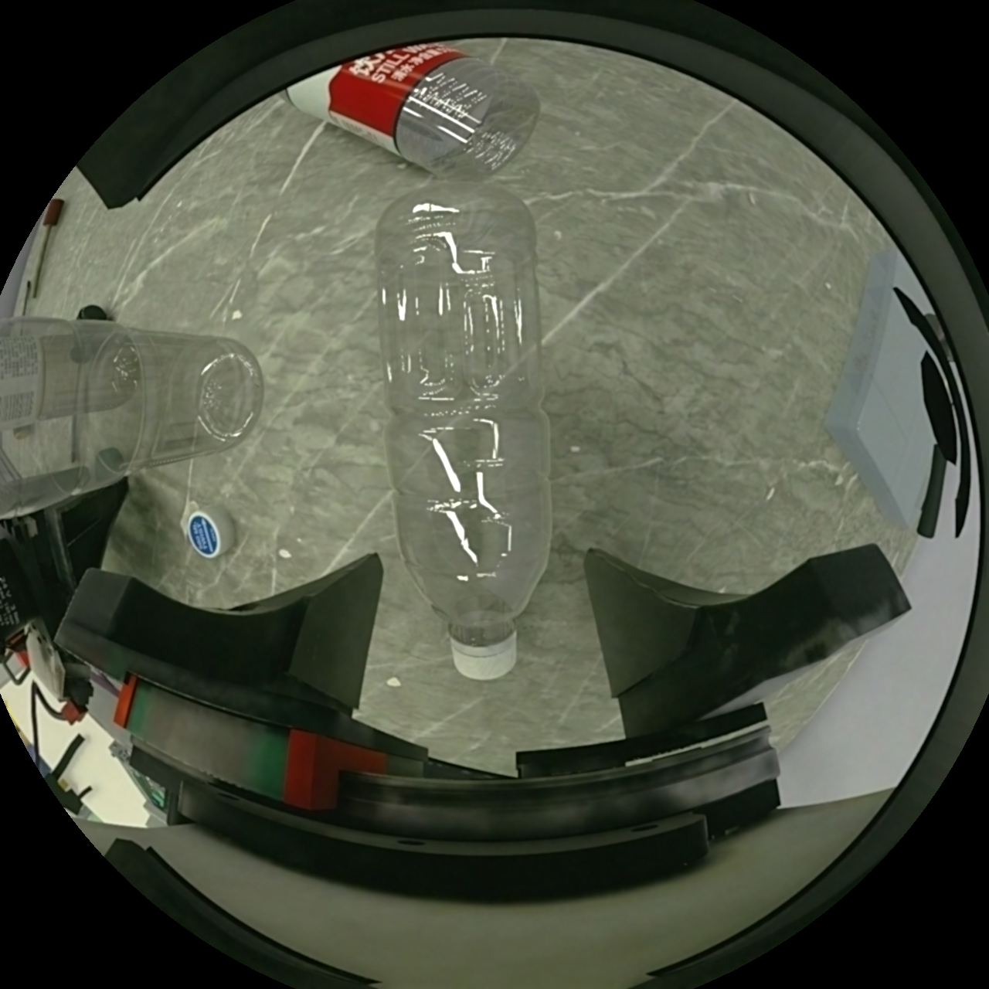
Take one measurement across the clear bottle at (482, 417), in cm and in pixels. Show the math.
Actual span ≈ 5.6 cm
Edges: (387, 422), (546, 415)
Span in the image = sqrt((546 - 387)^2 + (422 - 415)^2) = 159 px
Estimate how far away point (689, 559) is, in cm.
18.9
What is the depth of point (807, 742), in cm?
26.6
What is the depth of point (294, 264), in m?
0.149
